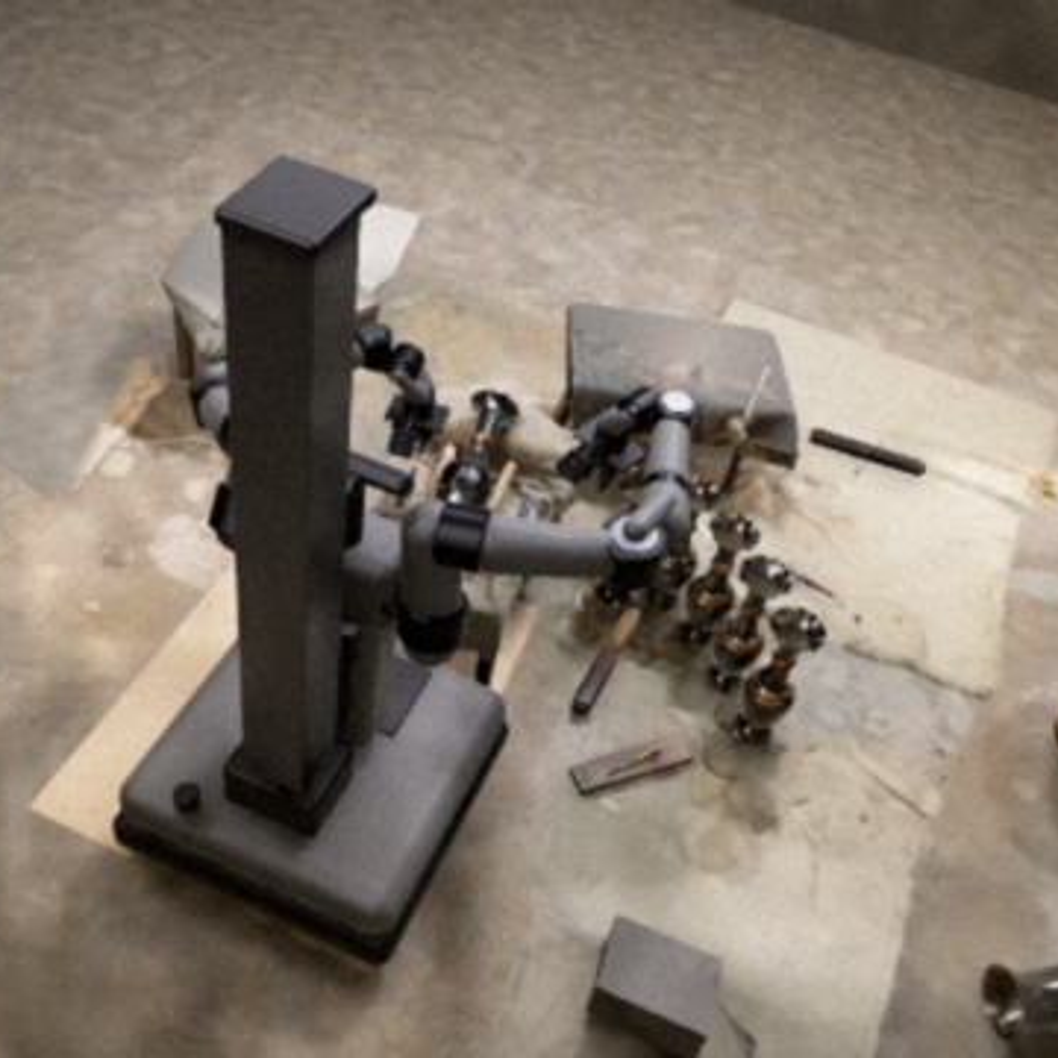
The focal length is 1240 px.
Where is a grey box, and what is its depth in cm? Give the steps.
Location: (627, 985)
Edge pixels: (599, 963), (714, 1013)
Size in pixels = √((714 − 599)² + (1013 − 963)²) = 125 px
Physical size ≈ 18.3 cm
Depth = focal length × physical size / size in pixels = 1240 × 18.3 / 125 = 181.5 cm
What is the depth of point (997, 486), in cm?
295.0
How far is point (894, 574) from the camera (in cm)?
269.2
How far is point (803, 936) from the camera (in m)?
2.068
